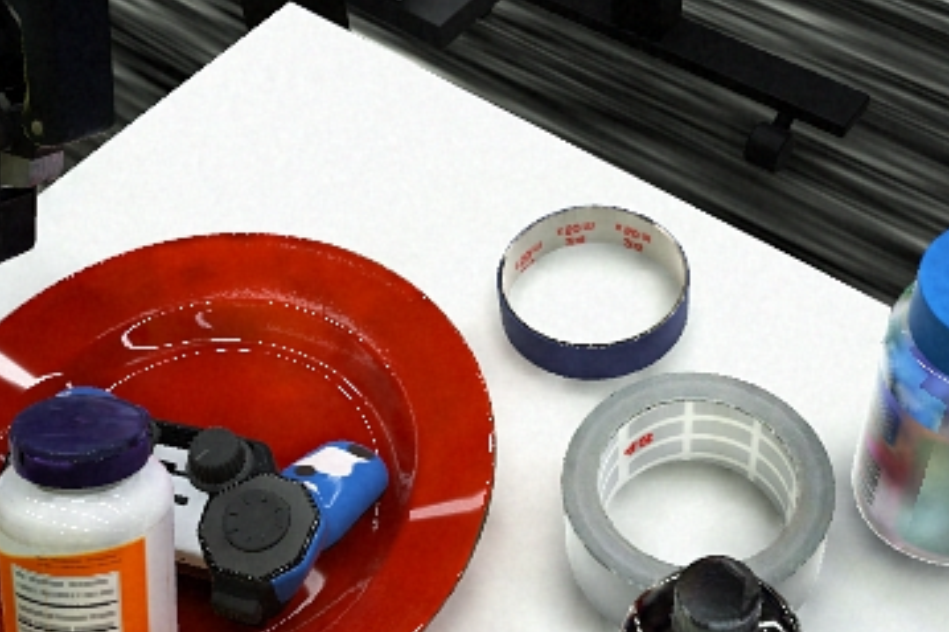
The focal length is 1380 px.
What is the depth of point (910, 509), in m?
0.524
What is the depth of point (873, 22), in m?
1.835
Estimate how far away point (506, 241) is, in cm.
67.1
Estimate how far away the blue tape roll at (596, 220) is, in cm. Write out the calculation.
Physical span ≈ 8.6 cm
Edges: (496, 292), (689, 292)
Apparent span = 689 - 496 = 193 px
Depth = focal length · physical span / apparent span = 1380 · 8.6 / 193 = 61.5 cm
